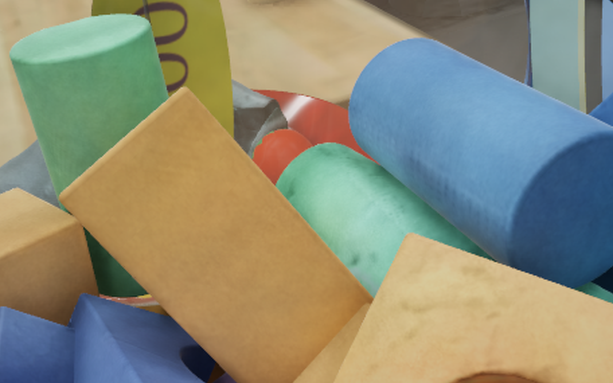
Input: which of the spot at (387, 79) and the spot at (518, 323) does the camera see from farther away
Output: the spot at (387, 79)
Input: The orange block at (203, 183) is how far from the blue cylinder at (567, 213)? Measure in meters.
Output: roughly 0.078 m
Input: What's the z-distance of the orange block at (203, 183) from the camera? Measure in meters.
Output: roughly 0.173 m
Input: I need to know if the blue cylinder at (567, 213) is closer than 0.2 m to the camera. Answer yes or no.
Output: yes
